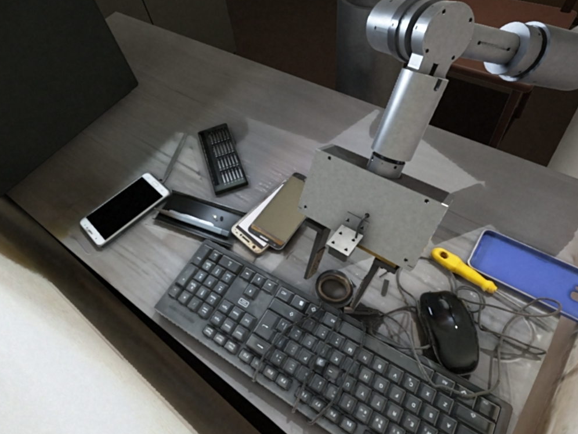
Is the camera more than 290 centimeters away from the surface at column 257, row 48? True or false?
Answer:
False.
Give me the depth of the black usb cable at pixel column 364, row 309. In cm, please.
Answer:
47.1 centimeters.
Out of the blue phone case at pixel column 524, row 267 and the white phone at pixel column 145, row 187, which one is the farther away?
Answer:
The white phone.
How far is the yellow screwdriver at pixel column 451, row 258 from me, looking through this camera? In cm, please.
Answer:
50.0 centimeters.
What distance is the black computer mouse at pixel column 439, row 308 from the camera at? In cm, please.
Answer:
44.9 centimeters.
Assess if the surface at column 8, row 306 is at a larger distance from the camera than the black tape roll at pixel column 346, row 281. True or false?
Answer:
False.
